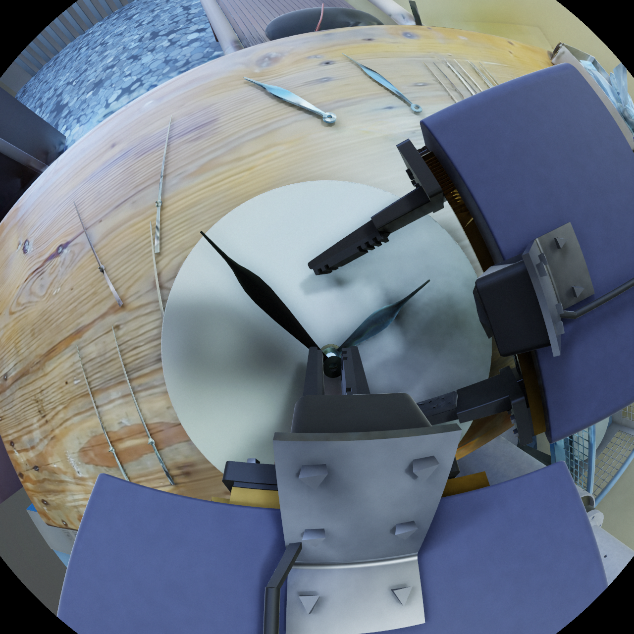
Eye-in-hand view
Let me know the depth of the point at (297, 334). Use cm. around 12.8 cm
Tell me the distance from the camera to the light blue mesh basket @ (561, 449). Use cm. around 44.5 cm
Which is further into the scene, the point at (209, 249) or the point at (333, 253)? the point at (209, 249)
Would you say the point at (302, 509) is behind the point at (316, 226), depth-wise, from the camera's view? no
